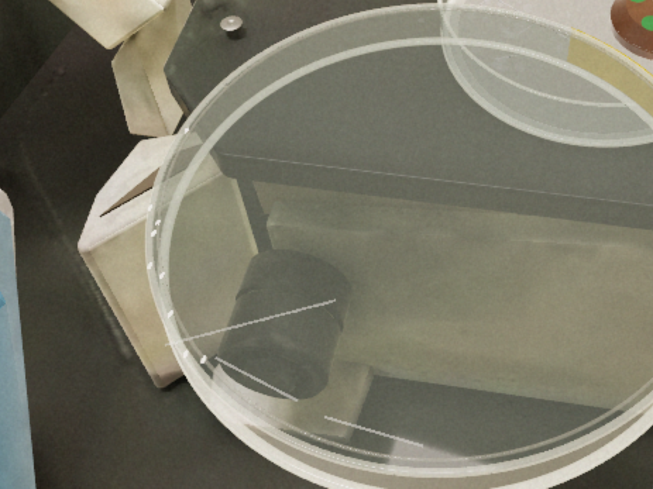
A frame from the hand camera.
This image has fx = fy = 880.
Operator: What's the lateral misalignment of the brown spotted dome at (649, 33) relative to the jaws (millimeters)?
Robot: 57 millimetres right
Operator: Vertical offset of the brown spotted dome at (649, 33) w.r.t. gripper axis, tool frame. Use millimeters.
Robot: 23 millimetres up
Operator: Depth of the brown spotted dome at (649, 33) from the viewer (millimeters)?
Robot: ~246 millimetres
